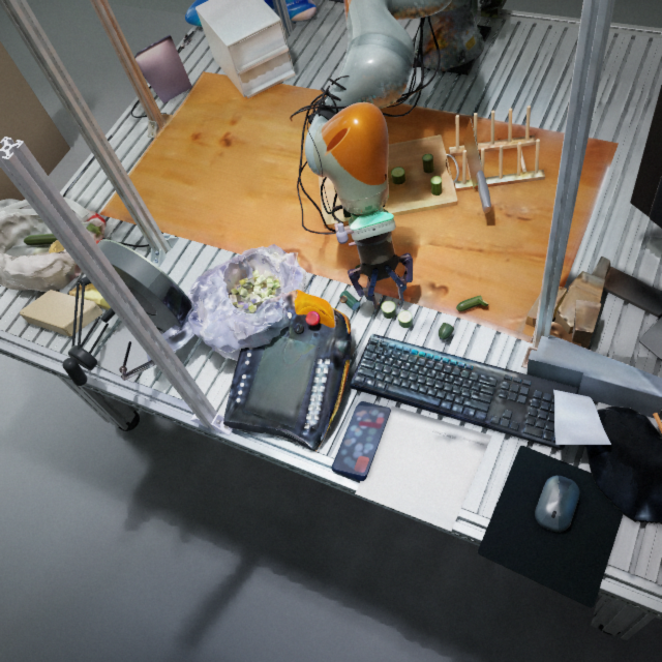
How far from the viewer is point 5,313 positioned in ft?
5.799

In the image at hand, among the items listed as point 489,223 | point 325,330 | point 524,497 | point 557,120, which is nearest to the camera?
point 524,497

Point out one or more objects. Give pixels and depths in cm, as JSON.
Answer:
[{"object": "box", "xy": [261, 67], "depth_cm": 199.8}, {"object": "wooden dish rack", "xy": [525, 177], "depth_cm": 168.9}, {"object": "plastic bag", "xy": [221, 298], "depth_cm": 152.2}, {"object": "black keyboard", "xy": [415, 380], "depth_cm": 144.7}]

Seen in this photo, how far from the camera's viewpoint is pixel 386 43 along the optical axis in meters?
1.333

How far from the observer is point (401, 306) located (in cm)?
159.2

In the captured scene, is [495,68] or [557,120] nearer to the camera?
[557,120]

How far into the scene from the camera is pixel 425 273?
160.7 cm

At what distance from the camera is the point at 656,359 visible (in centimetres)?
140.7

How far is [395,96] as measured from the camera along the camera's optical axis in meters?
1.385

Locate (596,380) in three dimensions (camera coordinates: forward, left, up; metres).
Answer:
(1.325, -0.502, -0.093)

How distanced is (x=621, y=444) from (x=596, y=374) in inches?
5.29

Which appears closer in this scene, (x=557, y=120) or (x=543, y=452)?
(x=543, y=452)

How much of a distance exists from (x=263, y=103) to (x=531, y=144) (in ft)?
2.517

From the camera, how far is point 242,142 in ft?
6.383

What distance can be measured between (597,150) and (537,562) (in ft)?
3.327

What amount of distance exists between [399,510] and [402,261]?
510mm

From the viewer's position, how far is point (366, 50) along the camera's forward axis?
1332mm

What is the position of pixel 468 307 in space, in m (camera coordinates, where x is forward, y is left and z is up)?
(1.523, -0.298, 0.051)
